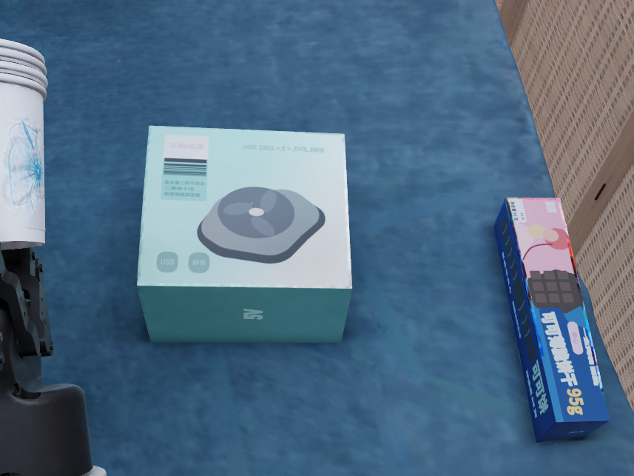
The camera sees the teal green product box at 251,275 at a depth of 64 cm.
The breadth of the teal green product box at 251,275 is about 17 cm.
